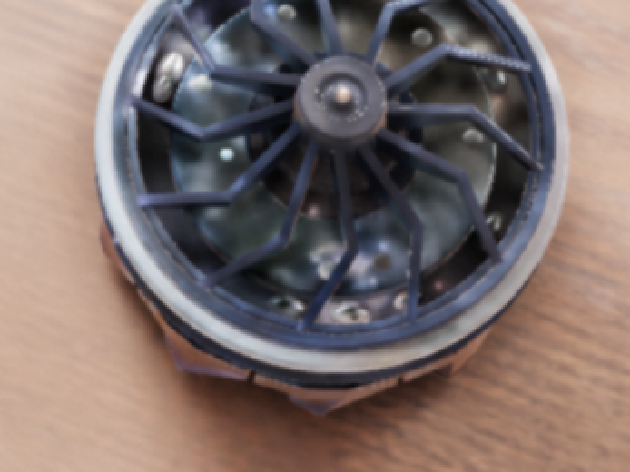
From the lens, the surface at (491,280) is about 20 inches away.
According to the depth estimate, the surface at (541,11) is 21 inches from the camera.
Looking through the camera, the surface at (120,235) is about 20 inches away.
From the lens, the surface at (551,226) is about 20 inches away.
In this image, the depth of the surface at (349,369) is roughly 20 inches.
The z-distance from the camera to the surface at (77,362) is 20 inches.
